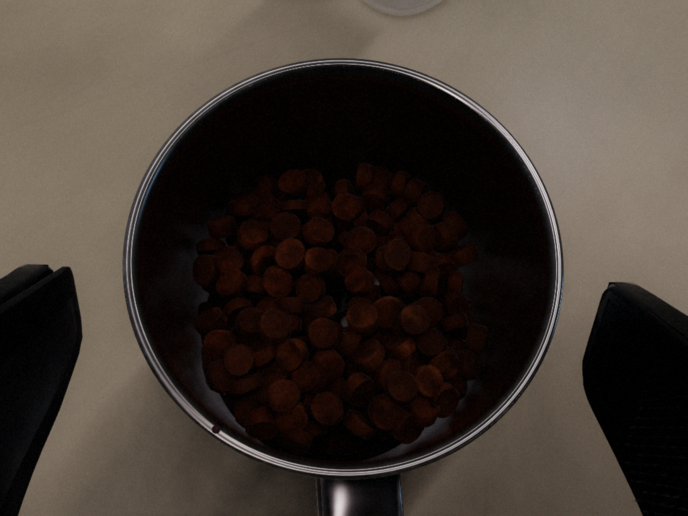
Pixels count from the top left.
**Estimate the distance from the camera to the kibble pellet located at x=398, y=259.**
15.1 cm

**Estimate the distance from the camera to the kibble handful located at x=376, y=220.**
15.7 cm

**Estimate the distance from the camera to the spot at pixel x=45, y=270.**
11.5 cm

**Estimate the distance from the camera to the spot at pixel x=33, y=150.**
21.0 cm

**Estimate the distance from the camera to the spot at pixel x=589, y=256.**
20.7 cm

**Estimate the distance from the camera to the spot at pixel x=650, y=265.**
20.7 cm

